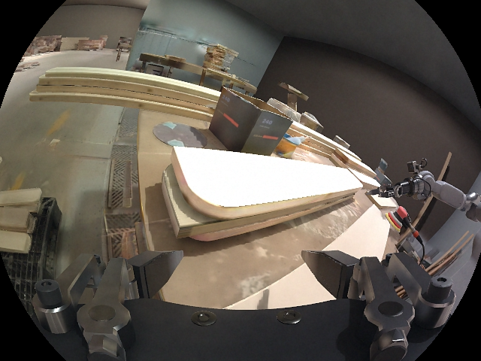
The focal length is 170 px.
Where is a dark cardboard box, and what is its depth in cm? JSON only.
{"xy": [233, 116], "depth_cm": 34.6}
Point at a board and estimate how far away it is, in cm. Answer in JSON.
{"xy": [243, 183], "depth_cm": 19.2}
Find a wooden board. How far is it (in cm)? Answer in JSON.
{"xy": [189, 227], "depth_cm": 14.1}
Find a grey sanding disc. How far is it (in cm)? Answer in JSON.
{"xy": [179, 134], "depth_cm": 33.2}
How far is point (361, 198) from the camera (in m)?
0.589
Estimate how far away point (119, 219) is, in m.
0.834
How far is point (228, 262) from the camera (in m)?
0.170
